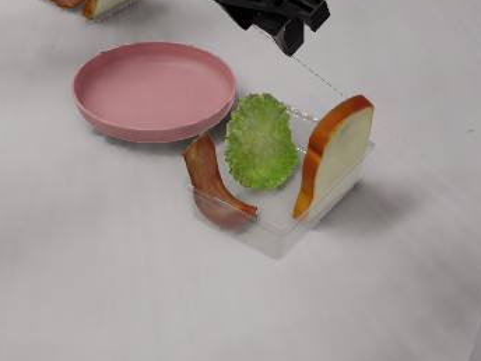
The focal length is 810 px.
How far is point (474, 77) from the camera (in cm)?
120.1
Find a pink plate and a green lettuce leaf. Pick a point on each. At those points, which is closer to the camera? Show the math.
Pink plate: at (146, 72), depth ≈ 110.7 cm
Green lettuce leaf: at (269, 150), depth ≈ 96.9 cm
Comparison: 96.9 < 110.7
Closer: green lettuce leaf
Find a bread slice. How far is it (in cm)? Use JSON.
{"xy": [337, 153], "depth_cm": 87.0}
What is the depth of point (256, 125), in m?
0.949
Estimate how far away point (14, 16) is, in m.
1.198
